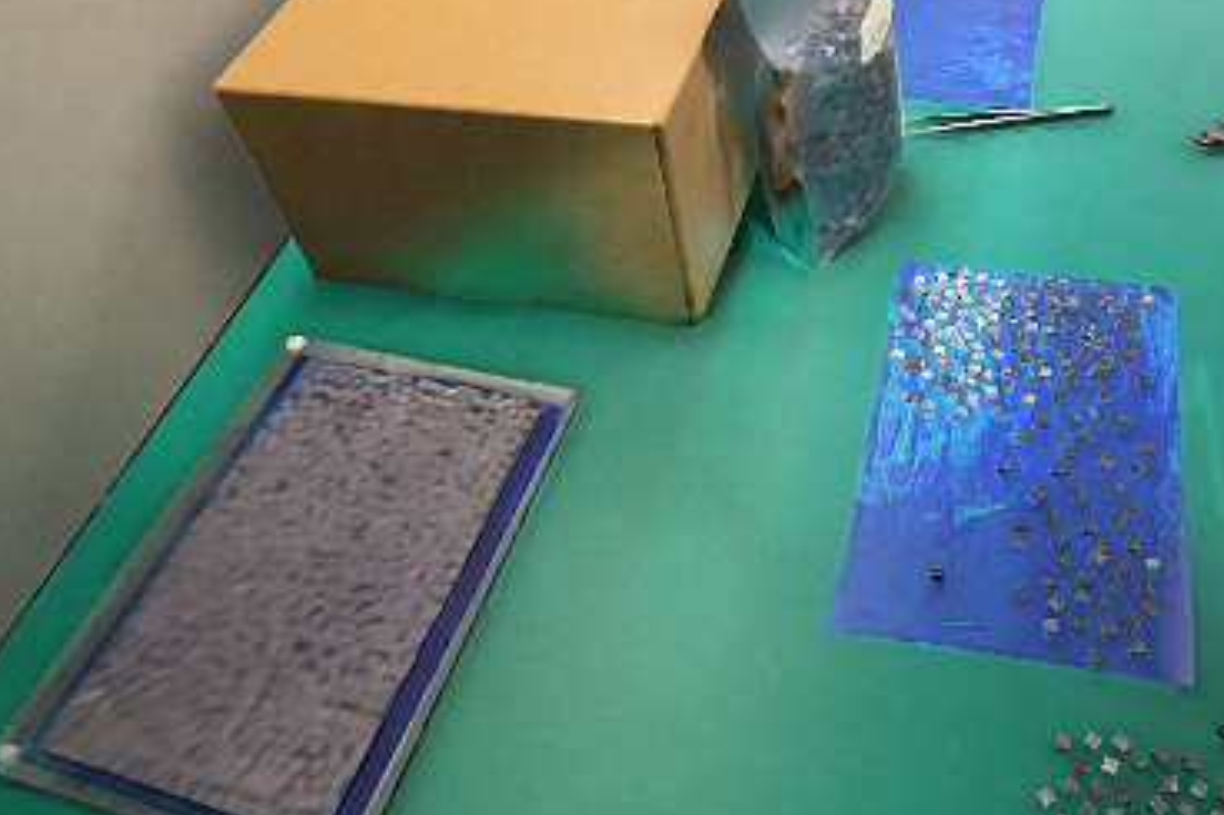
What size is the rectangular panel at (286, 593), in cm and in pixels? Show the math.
Real size ≈ 22.9 cm
Endpoints: (176, 814), (397, 372)
Size in pixels = √((397 − 176)² + (814 − 372)²) = 494 px
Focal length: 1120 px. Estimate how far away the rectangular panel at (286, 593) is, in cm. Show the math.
Depth = focal length × real size ÷ size in pixels = 1120 × 22.9 ÷ 494 = 51.9 cm
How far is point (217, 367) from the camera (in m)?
0.650
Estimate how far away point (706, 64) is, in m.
0.578
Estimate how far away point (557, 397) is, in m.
0.604
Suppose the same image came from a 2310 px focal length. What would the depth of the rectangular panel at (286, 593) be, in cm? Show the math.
Depth = focal length × real size ÷ size in pixels = 2310 × 22.9 ÷ 494 = 107.1 cm
